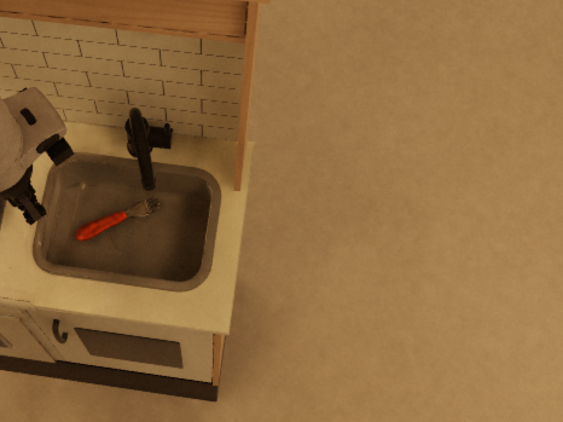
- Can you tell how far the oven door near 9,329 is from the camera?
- Close to 1.32 m.
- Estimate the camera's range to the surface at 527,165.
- Depth: 2.03 m.
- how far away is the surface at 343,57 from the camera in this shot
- Maybe 2.09 m.
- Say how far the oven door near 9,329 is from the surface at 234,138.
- About 0.46 m.
